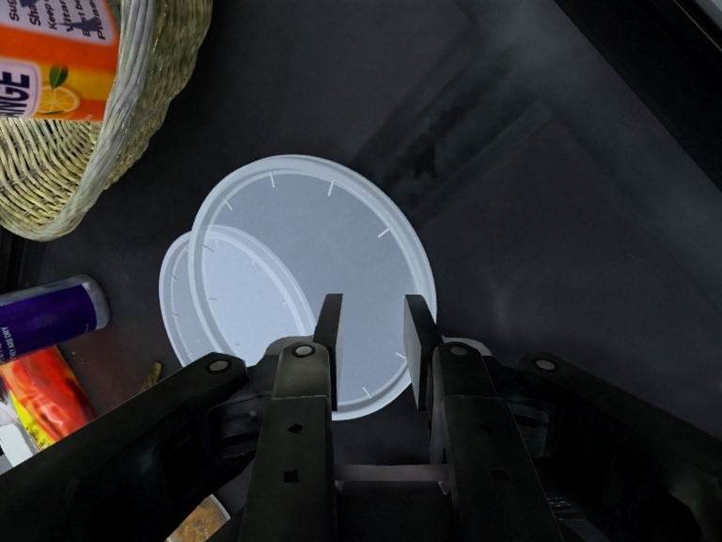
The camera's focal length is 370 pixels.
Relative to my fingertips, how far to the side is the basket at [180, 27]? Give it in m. 0.07 left
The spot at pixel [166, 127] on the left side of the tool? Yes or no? Yes
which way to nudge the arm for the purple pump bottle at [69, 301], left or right left
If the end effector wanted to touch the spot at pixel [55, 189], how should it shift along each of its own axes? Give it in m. 0.18 left / 0.04 up / 0.10 forward
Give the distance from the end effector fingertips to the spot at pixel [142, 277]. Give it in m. 0.19
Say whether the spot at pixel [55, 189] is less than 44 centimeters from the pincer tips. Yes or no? Yes
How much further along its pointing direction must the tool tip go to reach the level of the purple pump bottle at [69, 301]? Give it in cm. 12
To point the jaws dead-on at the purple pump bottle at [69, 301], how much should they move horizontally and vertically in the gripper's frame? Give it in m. 0.21 left / 0.05 down
